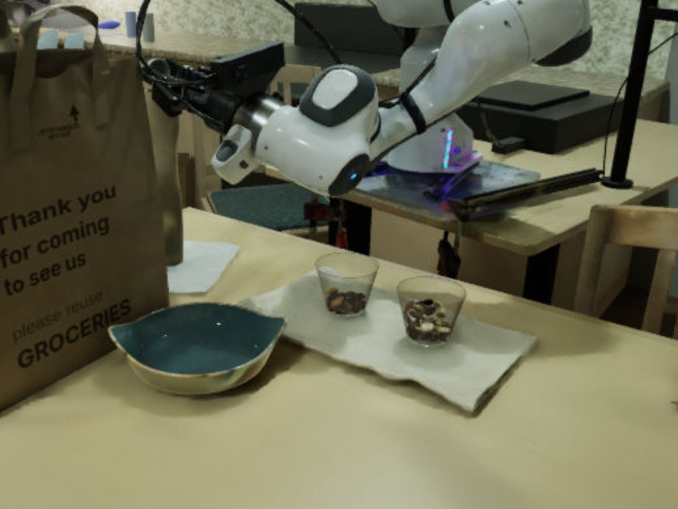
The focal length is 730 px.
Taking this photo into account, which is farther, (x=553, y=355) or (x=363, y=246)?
(x=363, y=246)

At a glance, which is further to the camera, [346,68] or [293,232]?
[293,232]

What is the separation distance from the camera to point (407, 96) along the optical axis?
108.3 centimetres

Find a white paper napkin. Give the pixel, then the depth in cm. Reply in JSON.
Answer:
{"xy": [199, 259], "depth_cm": 118.7}

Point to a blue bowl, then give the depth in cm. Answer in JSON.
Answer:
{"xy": [193, 365], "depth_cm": 87.3}

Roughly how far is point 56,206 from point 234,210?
5.125ft

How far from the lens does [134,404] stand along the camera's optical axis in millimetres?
808

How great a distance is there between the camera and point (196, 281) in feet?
3.64

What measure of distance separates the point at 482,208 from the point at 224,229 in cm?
48.6

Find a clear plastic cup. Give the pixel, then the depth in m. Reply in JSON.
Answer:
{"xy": [432, 327], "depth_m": 0.913}

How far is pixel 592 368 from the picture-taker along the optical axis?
2.997 feet

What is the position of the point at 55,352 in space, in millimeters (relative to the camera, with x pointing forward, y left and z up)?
(836, 330, -114)

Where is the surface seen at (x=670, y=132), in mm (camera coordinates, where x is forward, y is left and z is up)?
(2111, -949, 349)

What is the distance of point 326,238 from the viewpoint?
2319 millimetres

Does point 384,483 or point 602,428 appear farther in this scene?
point 602,428

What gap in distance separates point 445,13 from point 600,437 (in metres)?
0.83

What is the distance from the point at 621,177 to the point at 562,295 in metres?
1.02

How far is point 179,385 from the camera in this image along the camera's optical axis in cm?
80.7

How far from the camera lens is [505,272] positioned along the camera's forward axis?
2.64 metres

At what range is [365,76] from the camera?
0.97m
